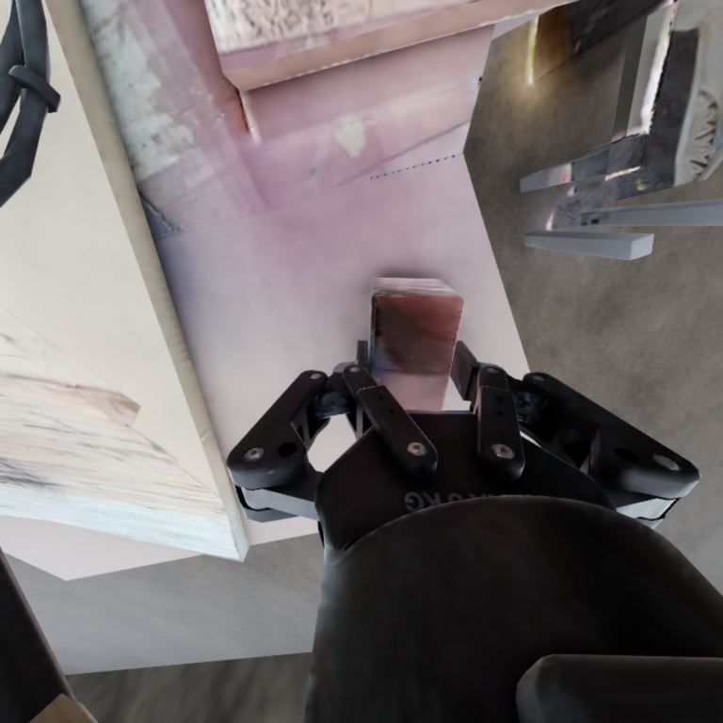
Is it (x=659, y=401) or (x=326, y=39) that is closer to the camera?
(x=326, y=39)

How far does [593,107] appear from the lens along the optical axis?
733 millimetres

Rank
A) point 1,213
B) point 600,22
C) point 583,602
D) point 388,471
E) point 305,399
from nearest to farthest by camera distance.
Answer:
point 583,602 < point 388,471 < point 305,399 < point 1,213 < point 600,22

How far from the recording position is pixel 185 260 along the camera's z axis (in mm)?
172

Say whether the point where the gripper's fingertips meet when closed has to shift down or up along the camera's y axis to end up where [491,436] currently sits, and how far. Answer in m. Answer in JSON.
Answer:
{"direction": "down", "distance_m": 0.030}

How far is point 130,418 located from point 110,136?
194mm

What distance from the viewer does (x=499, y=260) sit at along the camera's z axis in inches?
36.57

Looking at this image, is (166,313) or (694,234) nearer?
(166,313)

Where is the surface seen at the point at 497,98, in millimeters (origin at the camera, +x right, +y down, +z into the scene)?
(387, -748, 728)

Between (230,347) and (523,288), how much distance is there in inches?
42.86

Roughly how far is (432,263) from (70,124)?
201 mm

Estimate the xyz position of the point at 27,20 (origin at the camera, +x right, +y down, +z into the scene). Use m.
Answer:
(-0.088, -0.090, 0.068)

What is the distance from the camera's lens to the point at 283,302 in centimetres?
18.3

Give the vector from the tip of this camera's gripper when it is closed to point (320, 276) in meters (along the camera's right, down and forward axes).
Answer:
(-0.059, -0.051, 0.002)

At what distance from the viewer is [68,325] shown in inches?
6.94

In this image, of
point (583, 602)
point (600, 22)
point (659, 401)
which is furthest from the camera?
point (659, 401)

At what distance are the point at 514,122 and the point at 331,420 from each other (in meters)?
1.031

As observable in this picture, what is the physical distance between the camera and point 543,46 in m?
0.679

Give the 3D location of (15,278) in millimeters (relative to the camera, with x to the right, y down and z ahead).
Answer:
(-219, -53, 162)

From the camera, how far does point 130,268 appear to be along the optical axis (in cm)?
15.7

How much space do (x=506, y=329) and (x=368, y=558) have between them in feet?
0.615

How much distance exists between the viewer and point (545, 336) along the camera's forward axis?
106.2cm

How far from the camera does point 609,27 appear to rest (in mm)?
662

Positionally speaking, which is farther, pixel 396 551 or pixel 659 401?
pixel 659 401

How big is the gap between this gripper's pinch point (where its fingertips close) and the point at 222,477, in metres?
0.233

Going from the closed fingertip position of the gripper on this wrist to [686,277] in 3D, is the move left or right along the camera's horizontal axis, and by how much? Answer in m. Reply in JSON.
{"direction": "right", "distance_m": 1.162}

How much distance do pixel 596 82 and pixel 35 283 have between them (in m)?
1.247
